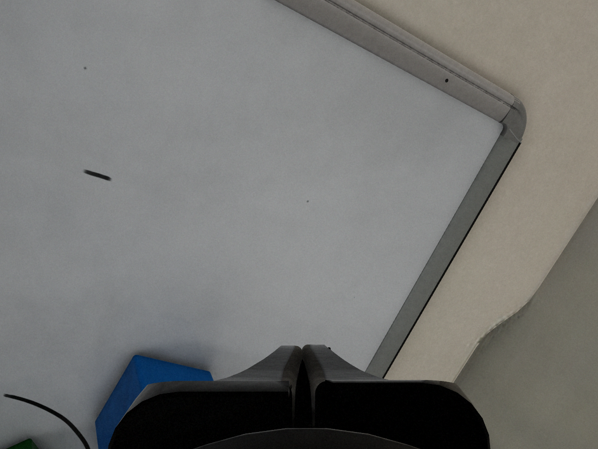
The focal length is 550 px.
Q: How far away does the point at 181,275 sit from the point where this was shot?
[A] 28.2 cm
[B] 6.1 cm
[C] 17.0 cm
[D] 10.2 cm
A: A
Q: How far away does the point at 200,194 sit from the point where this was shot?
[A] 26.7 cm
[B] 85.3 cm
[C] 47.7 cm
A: A
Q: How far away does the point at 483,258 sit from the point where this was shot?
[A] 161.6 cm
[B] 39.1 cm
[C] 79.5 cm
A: B
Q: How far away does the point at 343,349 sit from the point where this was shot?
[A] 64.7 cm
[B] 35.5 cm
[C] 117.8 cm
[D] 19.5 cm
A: B
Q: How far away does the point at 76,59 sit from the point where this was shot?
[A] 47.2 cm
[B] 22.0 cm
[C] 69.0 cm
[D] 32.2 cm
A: B
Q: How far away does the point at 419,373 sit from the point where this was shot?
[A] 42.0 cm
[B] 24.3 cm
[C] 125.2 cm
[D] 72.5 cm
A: A
